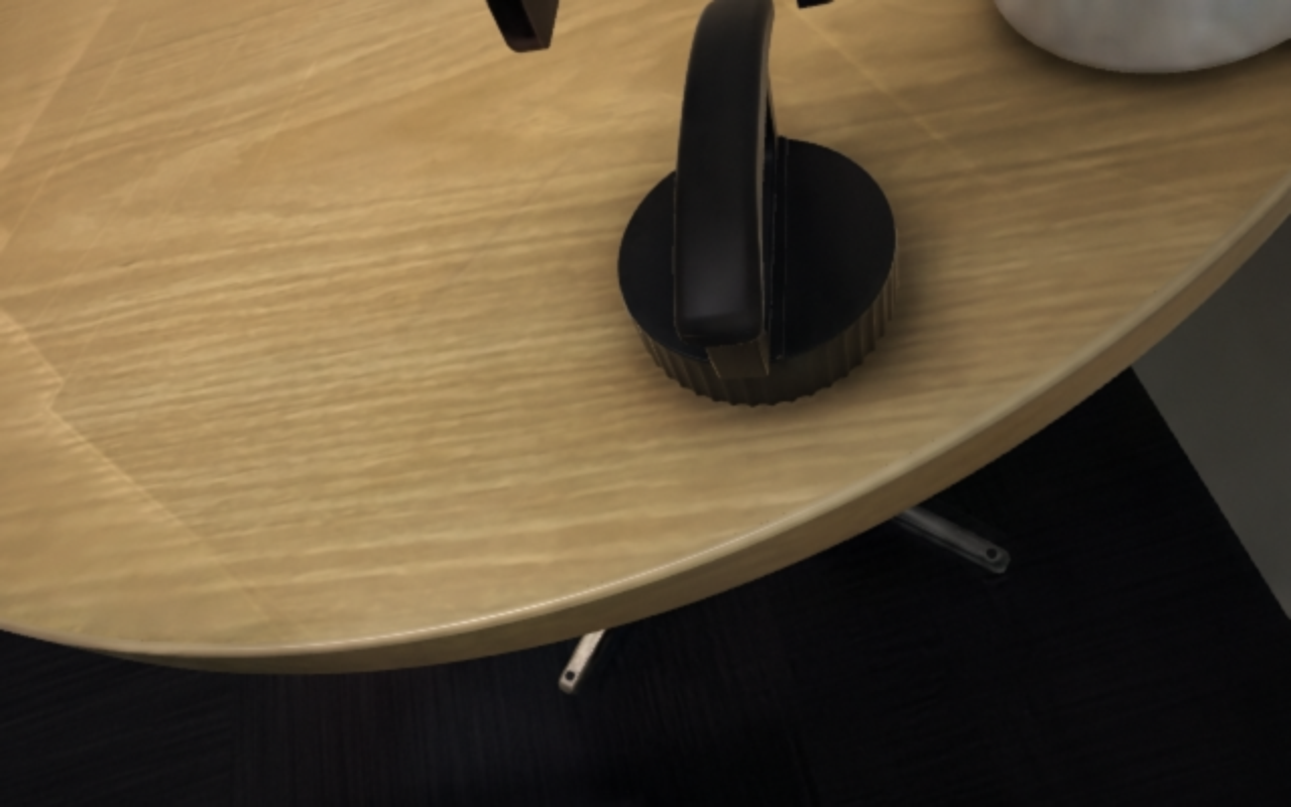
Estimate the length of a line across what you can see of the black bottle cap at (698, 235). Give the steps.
True span ≈ 6.4 cm
Endpoints: (619, 282), (840, 153)
Span in the image = √((840 - 619)² + (282 - 153)²) = 256 px
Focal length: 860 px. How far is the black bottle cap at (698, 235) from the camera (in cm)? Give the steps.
Distance = focal length · true span / span in the image = 860 · 6.4 / 256 = 21.5 cm
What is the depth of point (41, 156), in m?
0.34
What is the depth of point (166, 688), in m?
1.00
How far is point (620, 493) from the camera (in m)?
0.21
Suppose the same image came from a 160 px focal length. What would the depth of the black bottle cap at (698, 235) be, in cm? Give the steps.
Distance = focal length · true span / span in the image = 160 · 6.4 / 256 = 4.0 cm
